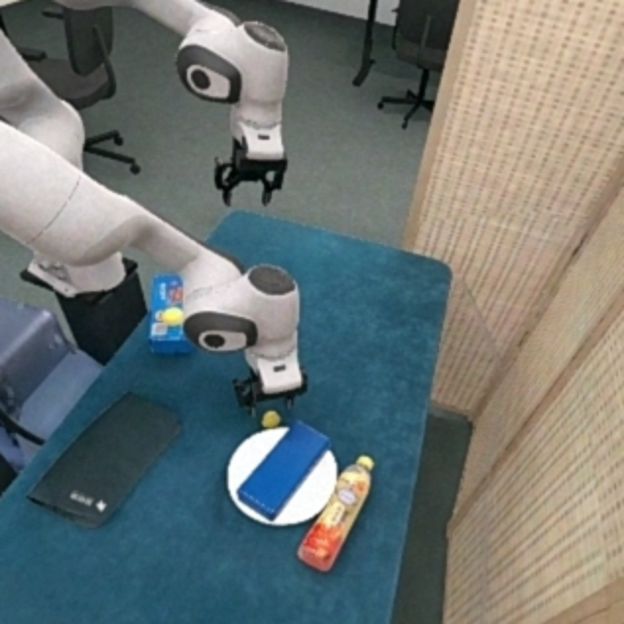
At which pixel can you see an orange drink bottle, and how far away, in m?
[329,524], 0.809 m

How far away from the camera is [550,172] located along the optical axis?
1.236 meters

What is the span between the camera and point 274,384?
2.617 feet

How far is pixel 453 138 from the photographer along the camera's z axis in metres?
1.278

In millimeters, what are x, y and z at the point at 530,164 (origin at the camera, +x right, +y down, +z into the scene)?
(565, -371, 1243)

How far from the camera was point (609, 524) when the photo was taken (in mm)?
681

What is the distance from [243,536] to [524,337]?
45.49 inches

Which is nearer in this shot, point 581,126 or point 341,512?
point 341,512

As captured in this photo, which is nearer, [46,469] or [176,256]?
[176,256]

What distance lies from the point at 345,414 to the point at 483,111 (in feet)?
2.647

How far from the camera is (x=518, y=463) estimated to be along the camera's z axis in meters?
1.122

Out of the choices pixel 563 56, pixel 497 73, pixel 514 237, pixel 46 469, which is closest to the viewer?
pixel 46 469

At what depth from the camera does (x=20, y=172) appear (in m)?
0.571

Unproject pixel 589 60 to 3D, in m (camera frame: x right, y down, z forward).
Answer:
(0.609, -0.542, 1.066)

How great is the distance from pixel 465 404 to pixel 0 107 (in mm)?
1662

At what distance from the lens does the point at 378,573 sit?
805 millimetres

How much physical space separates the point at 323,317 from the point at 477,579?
31.19 inches

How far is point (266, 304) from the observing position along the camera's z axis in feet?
2.412
